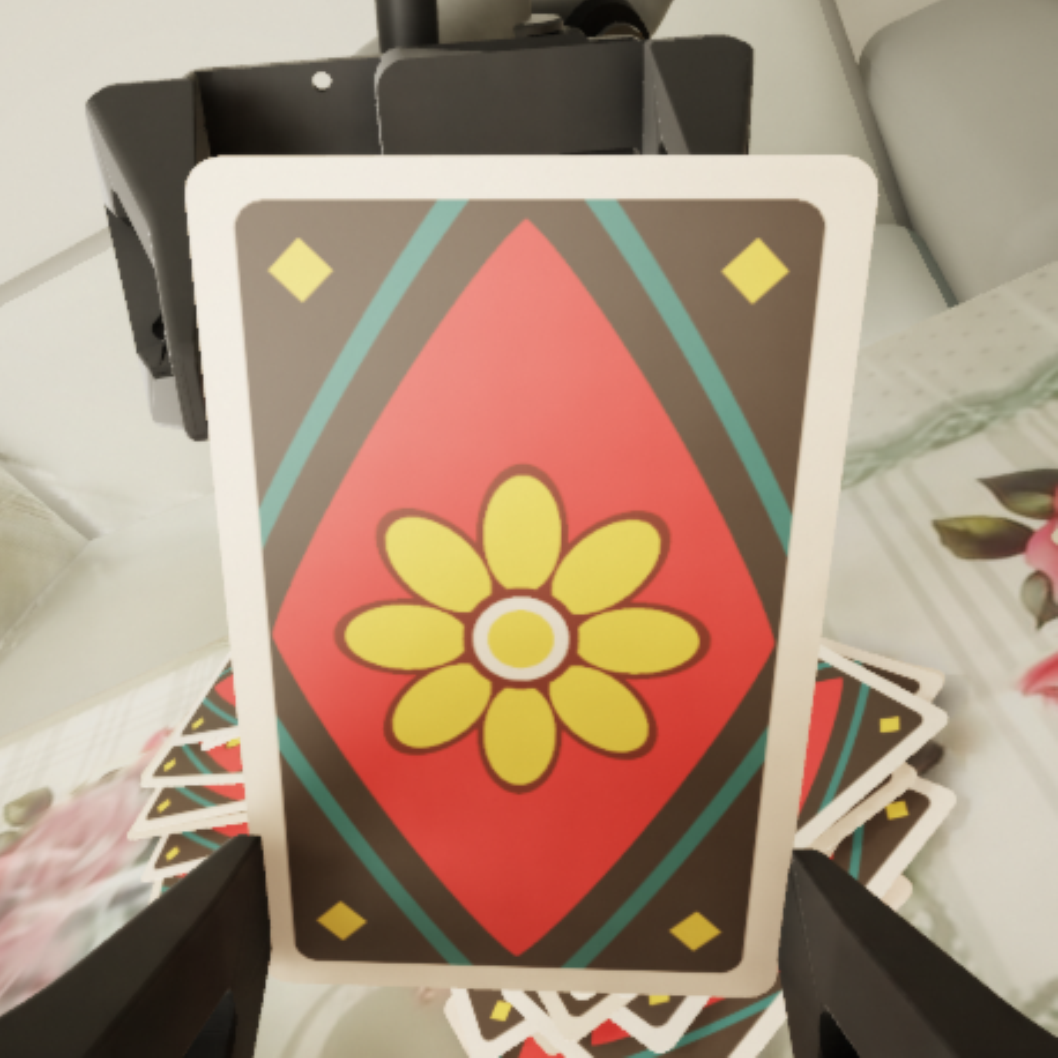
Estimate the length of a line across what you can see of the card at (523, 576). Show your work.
Real size ≈ 5.4 cm
Endpoints: (224, 576), (829, 576)
Apparent size = 829 − 224 = 605 px
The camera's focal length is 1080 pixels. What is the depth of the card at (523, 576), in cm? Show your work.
Distance from the camera = focal length × real size / apparent size = 1080 × 5.4 / 605 = 9.6 cm
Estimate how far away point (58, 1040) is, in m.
0.070
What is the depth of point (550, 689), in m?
0.101
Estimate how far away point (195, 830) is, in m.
0.328
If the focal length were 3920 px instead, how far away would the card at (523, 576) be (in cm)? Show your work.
Distance from the camera = focal length × real size / apparent size = 3920 × 5.4 / 605 = 35.0 cm
